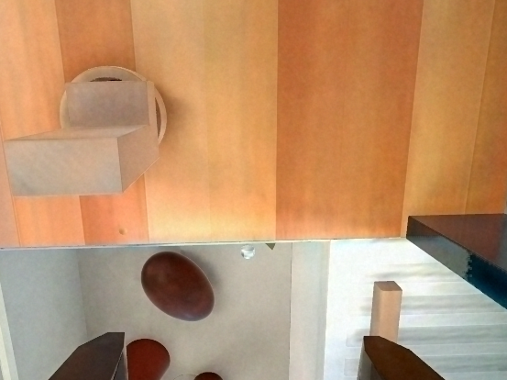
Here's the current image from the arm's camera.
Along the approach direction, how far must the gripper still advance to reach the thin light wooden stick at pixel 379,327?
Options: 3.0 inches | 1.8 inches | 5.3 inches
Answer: 3.0 inches
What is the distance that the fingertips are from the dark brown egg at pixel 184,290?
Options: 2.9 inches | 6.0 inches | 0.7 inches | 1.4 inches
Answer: 6.0 inches
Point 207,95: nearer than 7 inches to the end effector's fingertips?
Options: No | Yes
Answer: Yes
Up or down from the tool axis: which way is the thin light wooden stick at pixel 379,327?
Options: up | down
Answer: down
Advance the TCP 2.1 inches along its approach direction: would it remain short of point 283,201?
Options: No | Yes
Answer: Yes
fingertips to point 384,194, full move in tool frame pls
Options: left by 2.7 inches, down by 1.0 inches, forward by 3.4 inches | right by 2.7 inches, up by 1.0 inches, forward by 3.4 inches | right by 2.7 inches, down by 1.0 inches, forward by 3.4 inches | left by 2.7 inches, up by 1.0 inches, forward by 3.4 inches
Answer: right by 2.7 inches, up by 1.0 inches, forward by 3.4 inches
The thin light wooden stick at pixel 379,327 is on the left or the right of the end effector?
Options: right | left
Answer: right
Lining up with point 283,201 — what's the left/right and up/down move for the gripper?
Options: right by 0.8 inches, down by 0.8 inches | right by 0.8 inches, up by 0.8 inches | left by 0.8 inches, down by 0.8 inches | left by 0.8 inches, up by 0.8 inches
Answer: right by 0.8 inches, up by 0.8 inches
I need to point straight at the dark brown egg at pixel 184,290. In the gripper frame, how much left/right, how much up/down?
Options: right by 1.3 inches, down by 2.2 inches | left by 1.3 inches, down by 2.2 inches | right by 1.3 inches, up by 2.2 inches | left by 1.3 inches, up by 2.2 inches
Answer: left by 1.3 inches, down by 2.2 inches
